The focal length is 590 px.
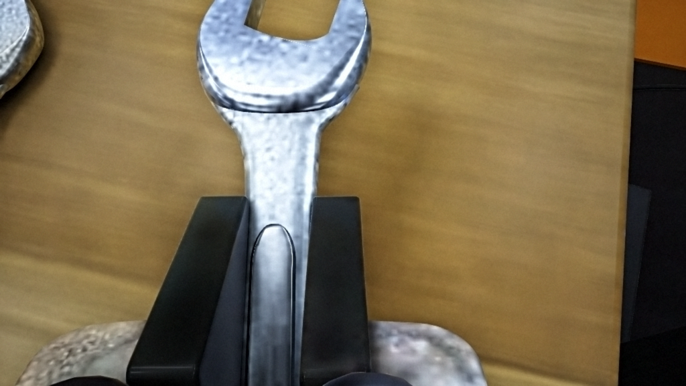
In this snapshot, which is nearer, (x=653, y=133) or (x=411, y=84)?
(x=411, y=84)

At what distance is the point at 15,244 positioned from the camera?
12.3cm

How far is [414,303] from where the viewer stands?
0.120 meters

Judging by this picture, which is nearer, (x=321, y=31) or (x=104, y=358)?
(x=104, y=358)

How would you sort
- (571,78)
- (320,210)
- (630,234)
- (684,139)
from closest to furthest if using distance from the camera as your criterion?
(320,210), (571,78), (630,234), (684,139)

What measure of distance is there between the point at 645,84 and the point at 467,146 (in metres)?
1.015

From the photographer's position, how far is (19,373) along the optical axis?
0.373 ft

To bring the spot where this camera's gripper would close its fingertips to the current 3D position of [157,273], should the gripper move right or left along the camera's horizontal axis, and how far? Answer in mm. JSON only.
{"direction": "left", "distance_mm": 29}

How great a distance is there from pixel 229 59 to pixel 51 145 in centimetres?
5.8

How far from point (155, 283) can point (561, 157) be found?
9.2 centimetres

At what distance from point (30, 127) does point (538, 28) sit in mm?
122

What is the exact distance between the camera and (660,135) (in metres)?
0.969

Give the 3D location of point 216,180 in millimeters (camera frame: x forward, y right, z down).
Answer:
(129, -28, -3)

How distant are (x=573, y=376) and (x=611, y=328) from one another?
1.3cm

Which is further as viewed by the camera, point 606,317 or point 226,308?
point 606,317

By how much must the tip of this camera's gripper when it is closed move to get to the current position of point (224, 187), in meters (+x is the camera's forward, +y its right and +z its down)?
(0.036, -0.016, -0.010)

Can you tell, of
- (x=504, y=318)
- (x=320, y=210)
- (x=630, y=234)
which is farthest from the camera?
(x=630, y=234)

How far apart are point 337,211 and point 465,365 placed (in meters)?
0.031

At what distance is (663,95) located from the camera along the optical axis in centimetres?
99.7

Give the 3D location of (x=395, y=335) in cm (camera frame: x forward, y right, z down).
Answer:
(6.5, 0.6, 1.6)

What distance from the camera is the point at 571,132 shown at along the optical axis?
13.5 centimetres

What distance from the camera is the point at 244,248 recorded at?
0.085 meters

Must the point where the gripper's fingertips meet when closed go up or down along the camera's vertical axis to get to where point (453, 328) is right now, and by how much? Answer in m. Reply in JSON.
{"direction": "down", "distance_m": 0.018}

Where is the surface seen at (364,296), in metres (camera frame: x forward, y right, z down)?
(0.067, 0.002, 0.012)

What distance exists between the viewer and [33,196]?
12.7 cm

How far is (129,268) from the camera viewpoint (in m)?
0.122

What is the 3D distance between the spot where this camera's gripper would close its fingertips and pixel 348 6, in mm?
44
